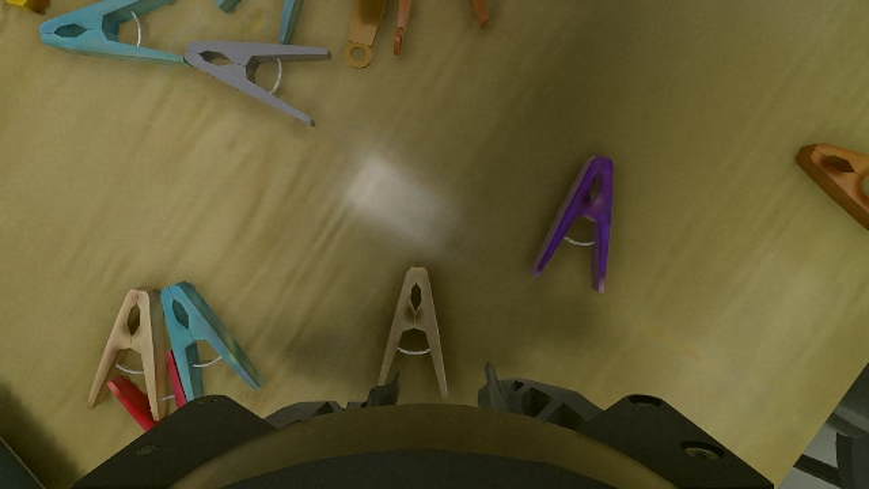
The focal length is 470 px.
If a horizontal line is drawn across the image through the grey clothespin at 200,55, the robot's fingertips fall below it.
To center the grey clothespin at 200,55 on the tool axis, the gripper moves 9.3 cm to the left and 11.6 cm up.
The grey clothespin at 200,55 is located 15.5 cm from the end effector's fingertips.
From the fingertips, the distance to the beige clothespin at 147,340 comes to 12.7 cm.
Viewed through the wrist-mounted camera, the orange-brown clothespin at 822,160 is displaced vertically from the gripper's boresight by 7.5 cm up.
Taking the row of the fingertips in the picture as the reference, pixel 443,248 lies above it.
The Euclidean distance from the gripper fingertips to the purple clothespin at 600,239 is 9.4 cm.
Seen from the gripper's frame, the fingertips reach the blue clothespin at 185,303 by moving 10.1 cm to the left, 1.7 cm up and 4.7 cm forward.
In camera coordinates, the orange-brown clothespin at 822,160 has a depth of 19.2 cm.
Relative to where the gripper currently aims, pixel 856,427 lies 29.5 cm to the right and 9.1 cm down.
